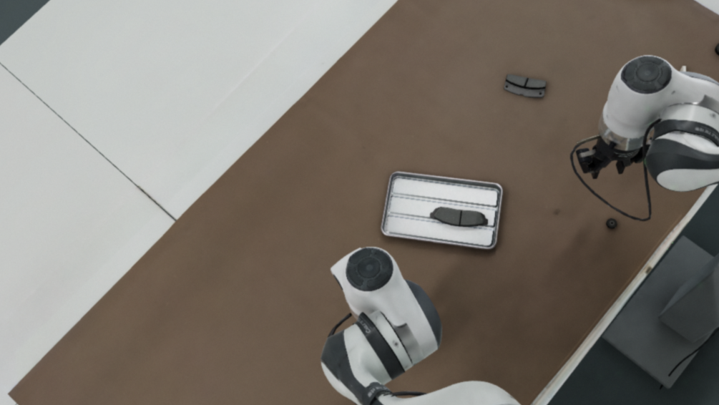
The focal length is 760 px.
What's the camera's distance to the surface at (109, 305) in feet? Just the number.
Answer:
5.2
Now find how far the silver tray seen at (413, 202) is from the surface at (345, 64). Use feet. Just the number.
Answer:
1.2
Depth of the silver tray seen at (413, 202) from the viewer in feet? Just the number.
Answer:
5.2
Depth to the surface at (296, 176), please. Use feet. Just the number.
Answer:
5.4
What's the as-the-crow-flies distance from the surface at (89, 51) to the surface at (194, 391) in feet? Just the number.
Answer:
2.8
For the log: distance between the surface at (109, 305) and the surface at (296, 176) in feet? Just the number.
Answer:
1.6
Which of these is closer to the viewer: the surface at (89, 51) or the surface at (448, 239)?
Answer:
surface at (448, 239)
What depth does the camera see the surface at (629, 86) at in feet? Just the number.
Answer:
3.7
